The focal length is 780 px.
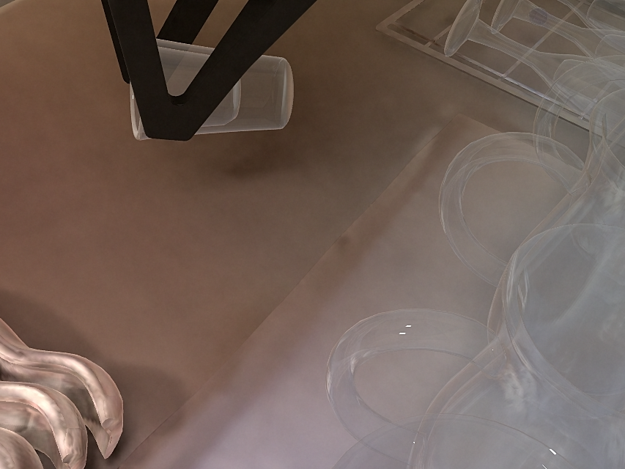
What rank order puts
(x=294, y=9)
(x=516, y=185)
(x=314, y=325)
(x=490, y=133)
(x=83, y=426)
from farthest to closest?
(x=490, y=133) > (x=516, y=185) > (x=314, y=325) > (x=294, y=9) > (x=83, y=426)

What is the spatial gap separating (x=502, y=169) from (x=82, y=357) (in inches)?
6.99

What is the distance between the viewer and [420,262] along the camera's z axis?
0.862ft

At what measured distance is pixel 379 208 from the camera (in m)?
0.28

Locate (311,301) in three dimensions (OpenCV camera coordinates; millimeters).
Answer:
(0, 21, 245)

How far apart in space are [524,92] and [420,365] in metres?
0.16

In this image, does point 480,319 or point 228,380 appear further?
point 480,319

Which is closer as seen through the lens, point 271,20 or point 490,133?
point 271,20

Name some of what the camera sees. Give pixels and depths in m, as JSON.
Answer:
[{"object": "wire rack", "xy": [407, 8], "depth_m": 0.373}, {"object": "small stemmed glass", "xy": [475, 28], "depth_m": 0.337}]

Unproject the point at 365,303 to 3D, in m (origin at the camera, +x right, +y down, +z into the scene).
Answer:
(0.017, 0.022, 0.247)

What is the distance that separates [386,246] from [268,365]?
64 millimetres

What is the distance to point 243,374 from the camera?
0.734 ft

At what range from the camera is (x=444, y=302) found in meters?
0.25

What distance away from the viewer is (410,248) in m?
0.27

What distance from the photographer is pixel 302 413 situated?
0.714 ft

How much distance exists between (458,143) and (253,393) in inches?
5.56

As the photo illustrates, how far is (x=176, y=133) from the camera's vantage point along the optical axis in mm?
245

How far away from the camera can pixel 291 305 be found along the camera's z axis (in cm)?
24.3
